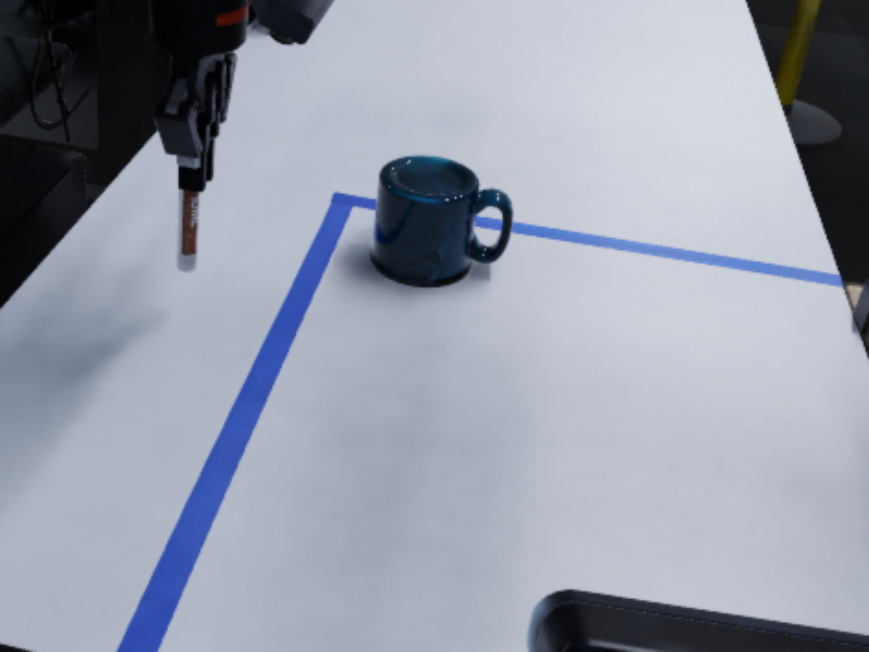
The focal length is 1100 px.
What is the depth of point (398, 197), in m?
1.014
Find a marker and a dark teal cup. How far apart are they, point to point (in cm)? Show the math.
Marker: at (188, 251), depth ≈ 94.6 cm
Dark teal cup: at (405, 242), depth ≈ 102.8 cm
Offset across the image ≈ 19.3 cm
Depth offset = 102.8 - 94.6 = 8.2 cm
Total distance = √(offset across the image² + depth offset²) = √(19.3² + 8.2²) = 21.0 cm
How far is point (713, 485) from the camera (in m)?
0.828
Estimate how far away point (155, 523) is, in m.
0.764
